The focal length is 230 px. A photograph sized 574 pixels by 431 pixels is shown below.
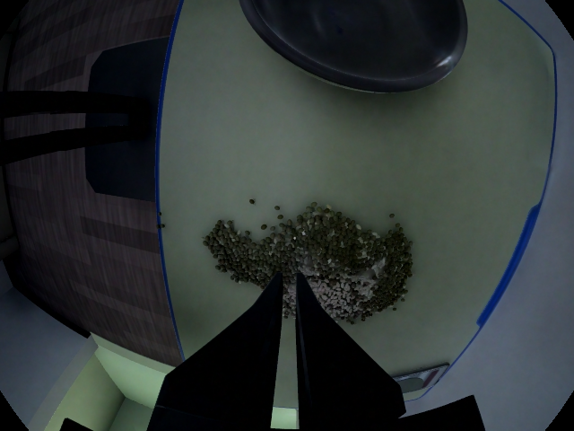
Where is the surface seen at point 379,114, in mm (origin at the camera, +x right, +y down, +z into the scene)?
(72, -78, 158)

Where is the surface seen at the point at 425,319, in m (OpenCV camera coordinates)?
(0.170, 0.127, 0.229)

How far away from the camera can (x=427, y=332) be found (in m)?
0.239

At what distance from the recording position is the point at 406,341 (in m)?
0.243

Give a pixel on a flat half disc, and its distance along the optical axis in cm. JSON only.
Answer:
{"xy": [407, 385], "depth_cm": 27.2}

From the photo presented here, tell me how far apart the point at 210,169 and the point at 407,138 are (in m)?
0.162

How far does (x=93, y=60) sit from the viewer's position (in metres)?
0.752

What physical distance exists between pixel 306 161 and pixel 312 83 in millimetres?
60

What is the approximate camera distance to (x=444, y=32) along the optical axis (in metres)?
0.093

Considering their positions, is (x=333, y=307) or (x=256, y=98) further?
(x=333, y=307)

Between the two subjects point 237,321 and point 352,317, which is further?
point 352,317

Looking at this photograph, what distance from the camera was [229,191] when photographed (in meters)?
0.183

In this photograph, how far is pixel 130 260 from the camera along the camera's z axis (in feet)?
3.800

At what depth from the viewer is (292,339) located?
24.0cm

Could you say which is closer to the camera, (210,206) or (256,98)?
(256,98)

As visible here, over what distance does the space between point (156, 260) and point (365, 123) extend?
130.6 centimetres

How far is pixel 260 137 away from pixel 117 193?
0.876 metres

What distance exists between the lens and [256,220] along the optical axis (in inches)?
7.52
